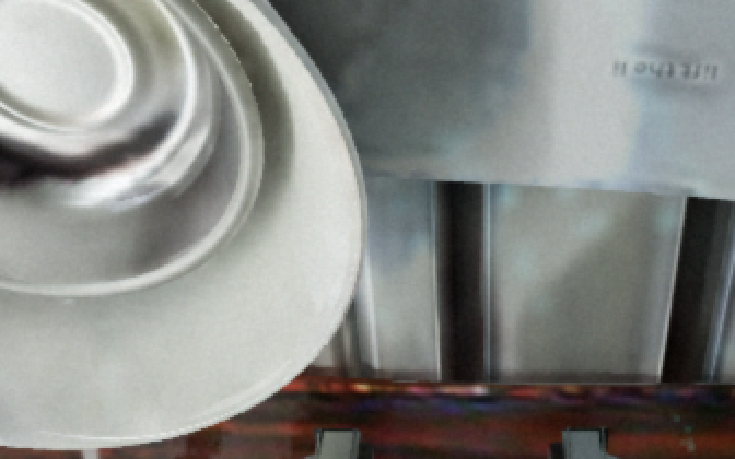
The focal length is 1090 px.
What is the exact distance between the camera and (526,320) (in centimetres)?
19.0

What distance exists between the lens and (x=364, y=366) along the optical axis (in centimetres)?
20.6

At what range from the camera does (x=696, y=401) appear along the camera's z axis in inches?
7.71

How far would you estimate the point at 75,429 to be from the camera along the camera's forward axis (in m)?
0.169

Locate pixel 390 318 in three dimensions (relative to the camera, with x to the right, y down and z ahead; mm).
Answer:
(4, 15, 194)

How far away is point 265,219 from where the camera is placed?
158 millimetres

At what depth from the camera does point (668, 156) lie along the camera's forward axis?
15.9cm

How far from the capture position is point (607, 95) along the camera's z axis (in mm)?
153

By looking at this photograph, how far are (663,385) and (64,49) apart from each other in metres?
0.116

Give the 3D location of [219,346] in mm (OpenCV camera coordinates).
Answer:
(-21, 17, 163)

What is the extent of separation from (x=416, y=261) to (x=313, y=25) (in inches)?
1.93

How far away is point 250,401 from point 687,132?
73 millimetres

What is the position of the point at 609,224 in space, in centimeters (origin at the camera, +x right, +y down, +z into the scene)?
(3.9, -0.1, 17.3)

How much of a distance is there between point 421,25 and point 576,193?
1.55 inches

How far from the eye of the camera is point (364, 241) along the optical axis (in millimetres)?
134

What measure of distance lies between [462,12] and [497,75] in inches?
0.45

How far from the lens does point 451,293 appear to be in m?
0.203
